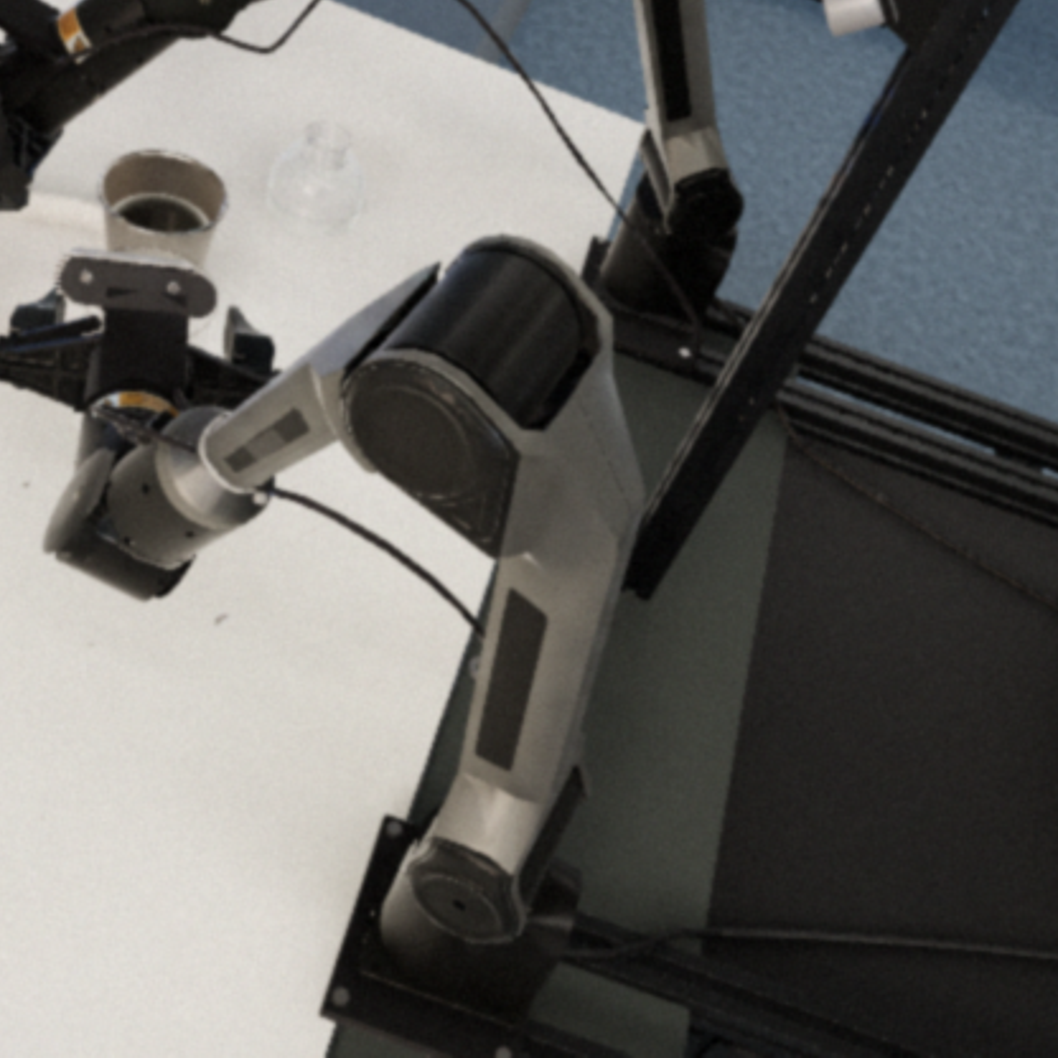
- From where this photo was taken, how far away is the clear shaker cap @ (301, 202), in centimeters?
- 115cm.
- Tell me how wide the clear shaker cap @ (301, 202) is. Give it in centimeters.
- 8cm.
